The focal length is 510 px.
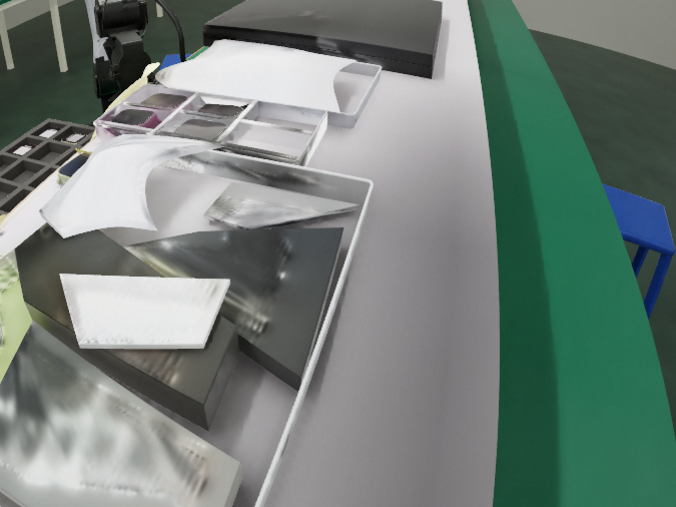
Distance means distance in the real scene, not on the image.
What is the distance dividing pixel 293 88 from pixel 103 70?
0.576 metres

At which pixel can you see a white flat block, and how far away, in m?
(157, 307), 0.280 m

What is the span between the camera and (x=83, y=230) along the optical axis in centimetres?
32.8

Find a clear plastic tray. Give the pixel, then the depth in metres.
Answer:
(278, 179), 0.439 metres

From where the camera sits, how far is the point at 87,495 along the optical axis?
7.97 inches

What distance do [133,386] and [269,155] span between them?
244mm

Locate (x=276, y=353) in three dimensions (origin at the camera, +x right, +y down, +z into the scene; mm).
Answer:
(-34, 57, 287)

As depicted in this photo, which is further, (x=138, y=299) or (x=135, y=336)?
(x=138, y=299)

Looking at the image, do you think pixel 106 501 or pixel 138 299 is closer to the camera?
pixel 106 501

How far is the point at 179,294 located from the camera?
290 millimetres

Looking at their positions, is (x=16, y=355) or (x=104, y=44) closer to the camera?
(x=16, y=355)

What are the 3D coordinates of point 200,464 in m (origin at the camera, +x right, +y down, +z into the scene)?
(-0.063, 0.102, 0.226)

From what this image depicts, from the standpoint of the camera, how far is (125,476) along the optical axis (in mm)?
214

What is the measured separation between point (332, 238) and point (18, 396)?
23.4 centimetres

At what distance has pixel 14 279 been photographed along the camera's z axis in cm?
32.4

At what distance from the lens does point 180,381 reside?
0.250 metres

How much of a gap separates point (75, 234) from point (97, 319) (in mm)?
91

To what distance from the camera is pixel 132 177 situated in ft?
1.215

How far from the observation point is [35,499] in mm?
194
